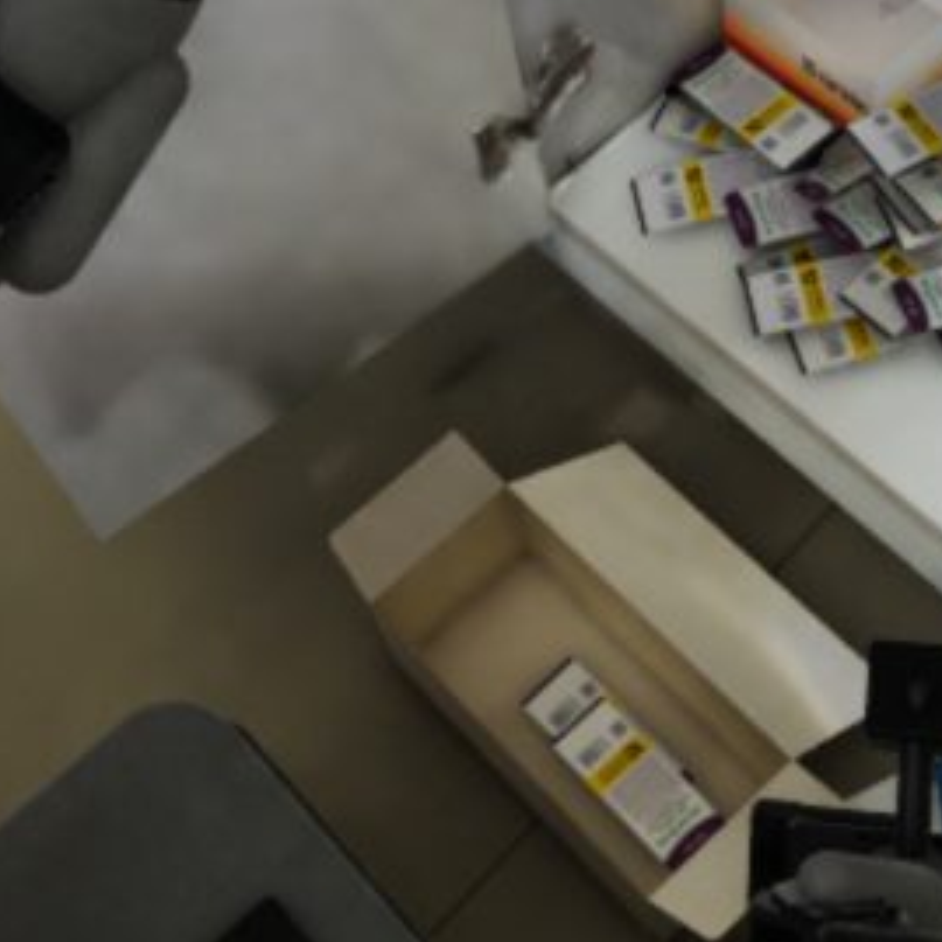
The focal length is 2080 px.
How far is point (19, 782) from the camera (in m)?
1.24
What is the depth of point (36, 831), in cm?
101.7
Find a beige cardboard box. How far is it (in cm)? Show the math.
Pixel: (435, 558)
Edge pixels: (494, 765), (732, 543)
Span in the image = √((732 − 494)² + (765 − 543)²) = 325 px
Real span ≈ 19.2 cm
Distance from the camera = focal length × real span ÷ span in the image = 2080 × 19.2 ÷ 325 = 122.9 cm
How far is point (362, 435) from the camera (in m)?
1.33
